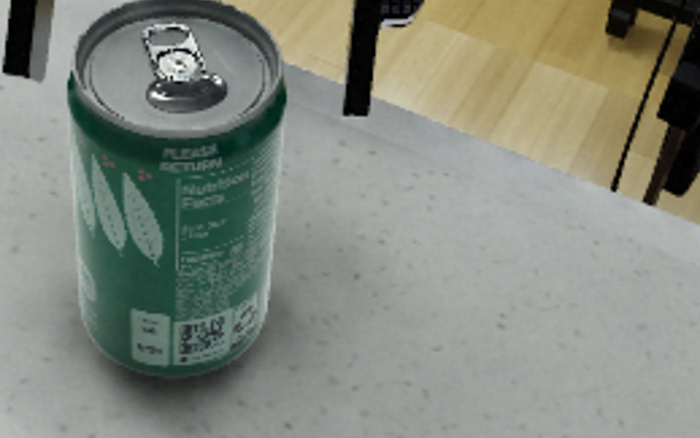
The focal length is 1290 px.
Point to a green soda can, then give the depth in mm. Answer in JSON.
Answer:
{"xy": [152, 131], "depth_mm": 311}

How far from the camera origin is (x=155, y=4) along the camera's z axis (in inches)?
13.62

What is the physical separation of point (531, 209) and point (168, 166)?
0.17 metres

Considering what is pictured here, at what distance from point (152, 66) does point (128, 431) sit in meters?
0.11

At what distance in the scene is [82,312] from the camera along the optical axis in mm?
387

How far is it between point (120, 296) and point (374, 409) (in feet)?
0.28

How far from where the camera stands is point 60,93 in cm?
46.7

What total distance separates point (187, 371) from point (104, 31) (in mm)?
105

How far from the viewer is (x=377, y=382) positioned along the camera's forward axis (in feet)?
1.30

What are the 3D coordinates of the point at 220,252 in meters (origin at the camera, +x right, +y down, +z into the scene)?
(-0.035, 0.009, 0.346)

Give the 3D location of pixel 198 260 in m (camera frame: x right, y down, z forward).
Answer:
(-0.040, 0.011, 0.345)

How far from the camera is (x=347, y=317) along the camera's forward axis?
411mm

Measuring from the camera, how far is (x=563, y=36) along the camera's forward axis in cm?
191.4

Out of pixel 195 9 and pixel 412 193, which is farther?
pixel 412 193

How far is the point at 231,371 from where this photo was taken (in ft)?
1.29

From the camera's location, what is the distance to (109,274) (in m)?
0.35

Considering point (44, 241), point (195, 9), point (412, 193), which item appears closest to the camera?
point (195, 9)

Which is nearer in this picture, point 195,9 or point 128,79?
point 128,79
